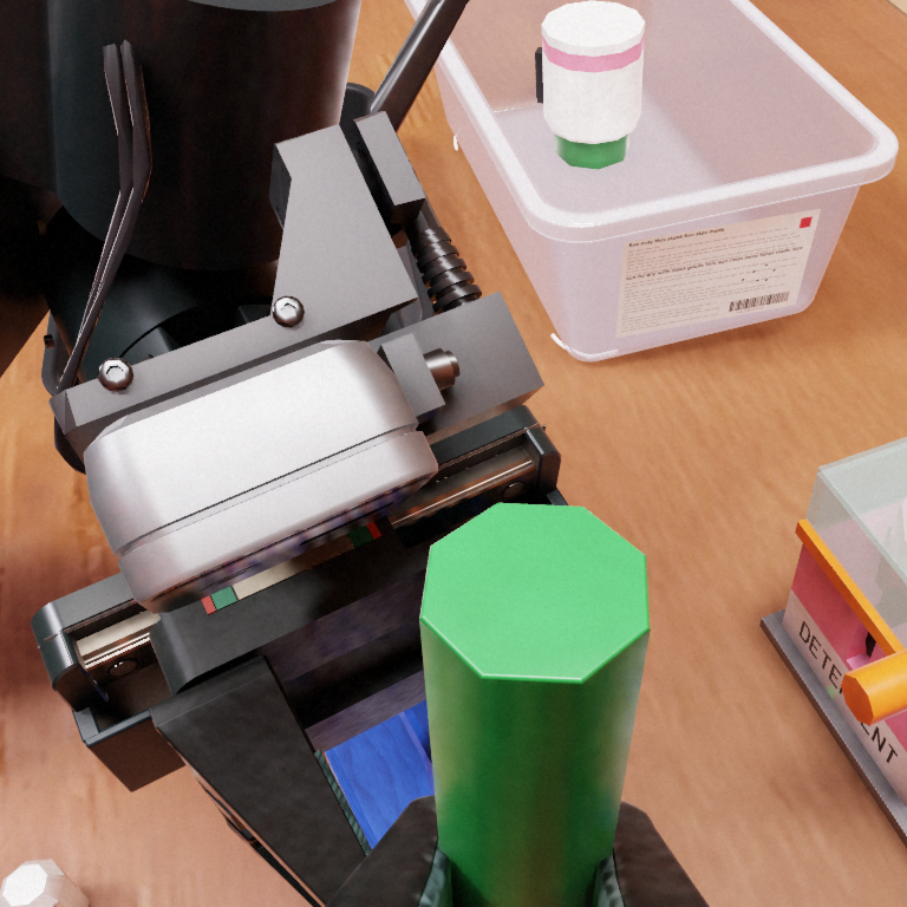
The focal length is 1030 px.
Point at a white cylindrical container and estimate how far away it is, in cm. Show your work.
Location: (605, 102)
Edge pixels: (535, 69), (642, 74)
Size in pixels = √((642 − 535)² + (74 − 69)²) = 107 px
Real size ≈ 6.8 cm
Distance from the camera = focal length × real size / size in pixels = 1030 × 6.8 / 107 = 65.5 cm
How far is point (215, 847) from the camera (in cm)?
37.0
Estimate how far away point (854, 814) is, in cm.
37.2
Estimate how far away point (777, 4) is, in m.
0.829
